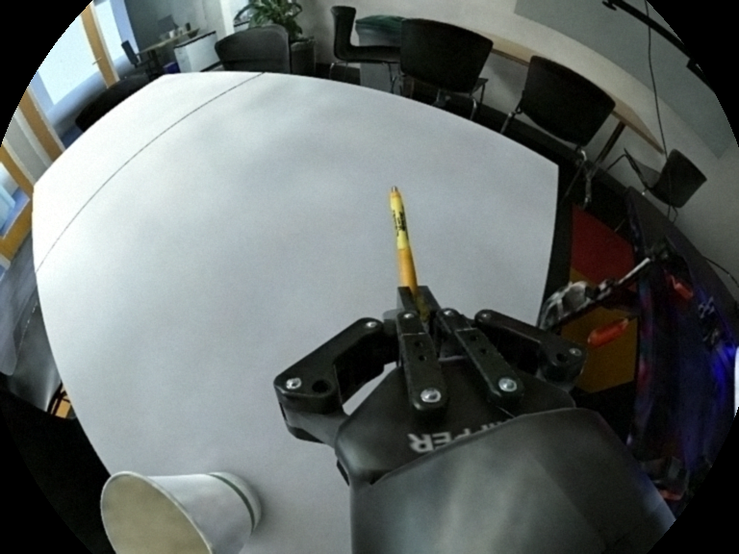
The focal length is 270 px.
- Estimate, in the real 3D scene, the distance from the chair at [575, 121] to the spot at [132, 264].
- 162.5 centimetres
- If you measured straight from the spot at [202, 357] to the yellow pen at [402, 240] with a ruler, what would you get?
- 21.0 centimetres
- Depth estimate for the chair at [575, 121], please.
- 87.9 centimetres
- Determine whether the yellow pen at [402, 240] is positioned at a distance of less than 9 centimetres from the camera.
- no
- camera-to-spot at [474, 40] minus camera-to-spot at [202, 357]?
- 60.6 centimetres
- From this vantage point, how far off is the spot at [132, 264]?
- 25.8 centimetres
